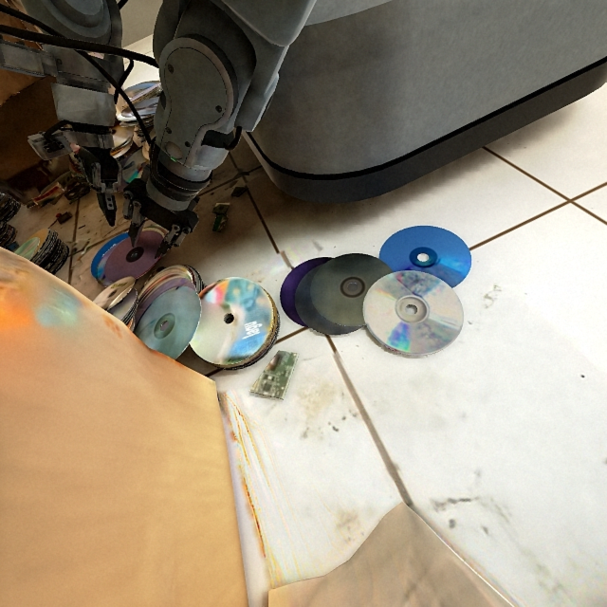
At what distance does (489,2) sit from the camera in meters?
0.260

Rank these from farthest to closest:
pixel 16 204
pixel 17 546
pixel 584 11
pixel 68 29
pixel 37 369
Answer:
pixel 16 204 → pixel 68 29 → pixel 584 11 → pixel 37 369 → pixel 17 546

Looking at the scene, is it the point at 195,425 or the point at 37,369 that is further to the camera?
the point at 195,425

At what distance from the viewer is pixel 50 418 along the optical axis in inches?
4.86

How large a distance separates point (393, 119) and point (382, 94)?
33 mm

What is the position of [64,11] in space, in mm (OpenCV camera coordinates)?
(-299, -366, 340)

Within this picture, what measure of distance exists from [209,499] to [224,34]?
37.0cm

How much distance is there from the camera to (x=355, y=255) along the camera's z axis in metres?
0.405

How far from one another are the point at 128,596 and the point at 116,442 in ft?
0.217

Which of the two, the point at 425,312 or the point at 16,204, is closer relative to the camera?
the point at 425,312

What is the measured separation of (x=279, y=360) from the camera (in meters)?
0.349

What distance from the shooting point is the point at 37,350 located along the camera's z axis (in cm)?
12.8

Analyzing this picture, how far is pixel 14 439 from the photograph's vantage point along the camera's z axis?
0.339 feet

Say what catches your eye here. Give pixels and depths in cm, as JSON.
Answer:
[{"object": "green board", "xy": [268, 385], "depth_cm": 33.6}]

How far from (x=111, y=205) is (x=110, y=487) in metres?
0.518

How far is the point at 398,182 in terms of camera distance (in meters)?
0.383

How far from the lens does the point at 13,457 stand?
10.0cm

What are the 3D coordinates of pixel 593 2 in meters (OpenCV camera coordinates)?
(0.318, -0.331, 0.298)
